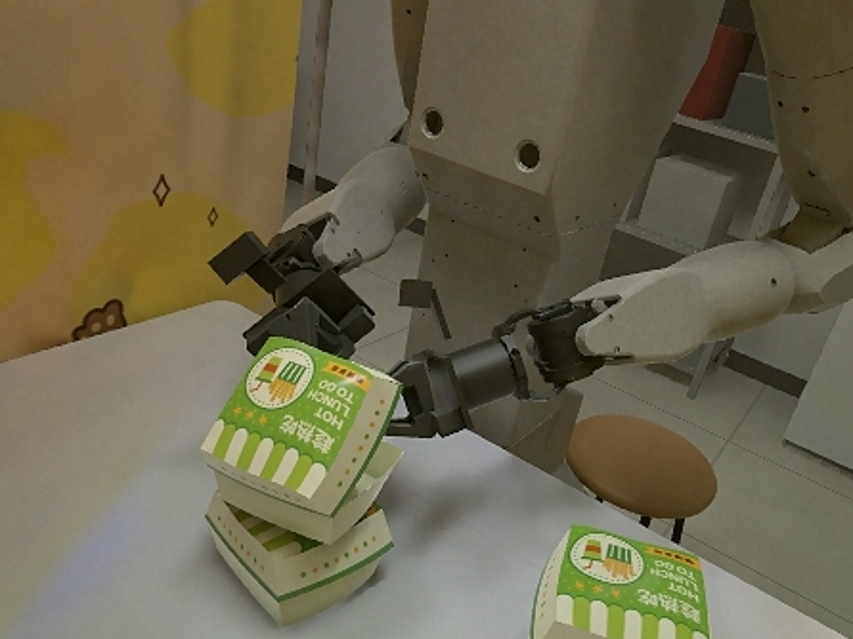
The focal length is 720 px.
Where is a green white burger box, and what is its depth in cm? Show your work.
Location: (287, 440)
Opposite edges: (266, 520), (347, 359)
Size in pixels = sqrt((347 - 266)**2 + (520 - 359)**2) = 180 px
Actual size ~ 14.5 cm
Depth = focal length * actual size / size in pixels = 720 * 14.5 / 180 = 58.0 cm
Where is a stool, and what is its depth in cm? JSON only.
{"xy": [639, 456], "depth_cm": 142.9}
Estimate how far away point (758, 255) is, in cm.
80.6
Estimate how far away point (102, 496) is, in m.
0.666
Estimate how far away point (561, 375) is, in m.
0.665
